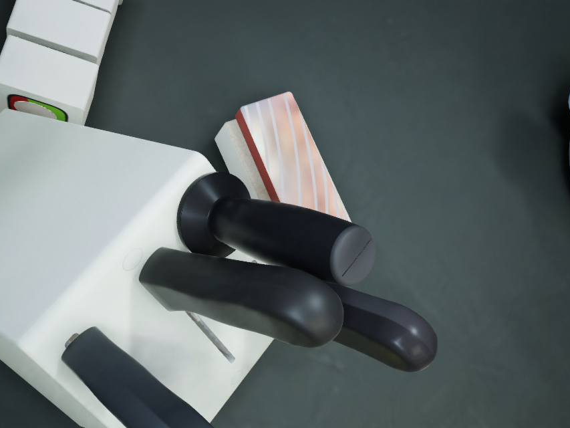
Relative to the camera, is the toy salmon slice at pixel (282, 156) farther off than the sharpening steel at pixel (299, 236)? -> yep
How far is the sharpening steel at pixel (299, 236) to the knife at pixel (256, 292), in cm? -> 1.7 cm
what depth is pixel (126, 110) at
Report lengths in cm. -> 33.8 cm
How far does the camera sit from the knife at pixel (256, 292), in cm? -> 16.0 cm
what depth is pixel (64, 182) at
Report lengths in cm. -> 22.3 cm
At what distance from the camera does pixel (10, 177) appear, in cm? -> 24.5 cm
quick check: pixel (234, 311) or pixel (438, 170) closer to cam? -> pixel (234, 311)
